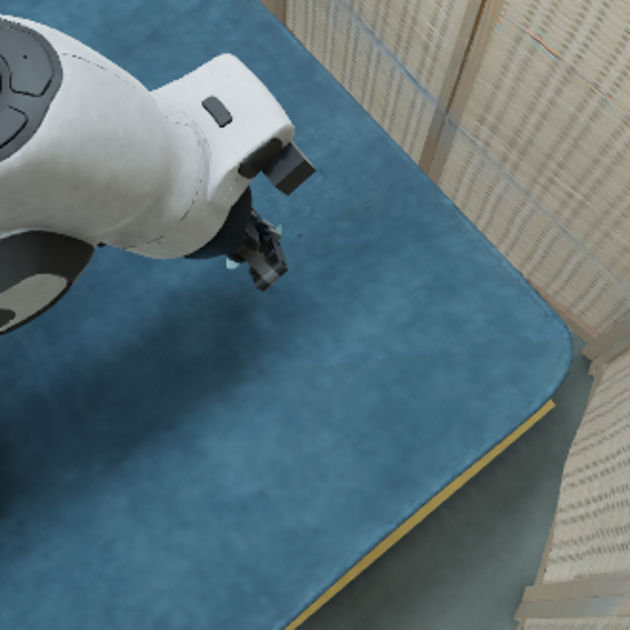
- For this image, determine the depth of pixel <292, 98>. Answer in centimeters.
- ~81 cm.
- What's the 3D distance pixel <292, 98> to pixel <56, 185> in centimeters?
- ~49 cm.
- the depth at pixel <472, 52> in centimeters?
- ~112 cm.
- Estimate how far from the lens pixel <2, 370> is. Answer in centimeters.
- ~70 cm.
- Compare the depth of pixel <145, 212> and pixel <244, 44>. Which is farther?
- Pixel <244, 44>.
- closest to cam between pixel <608, 368> and pixel <56, 185>?
- Pixel <56, 185>.
- What's the 3D distance pixel <2, 370> to pixel <244, 44> in centimeters?
- ~41 cm.
